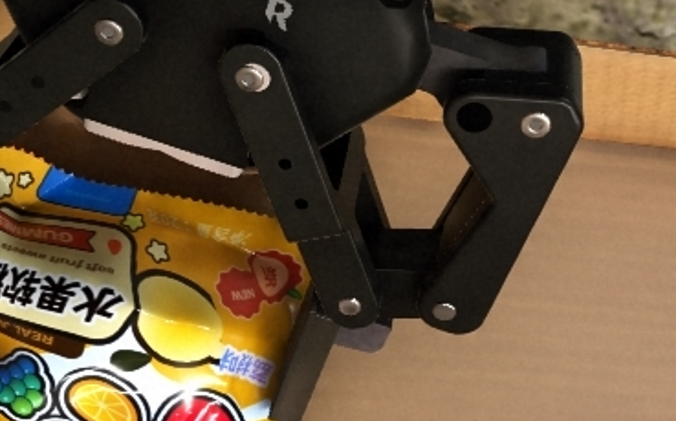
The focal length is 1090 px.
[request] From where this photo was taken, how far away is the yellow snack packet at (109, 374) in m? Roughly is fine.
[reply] 0.24 m
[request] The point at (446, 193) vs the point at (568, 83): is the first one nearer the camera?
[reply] nope
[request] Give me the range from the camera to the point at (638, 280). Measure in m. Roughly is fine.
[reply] 0.31 m
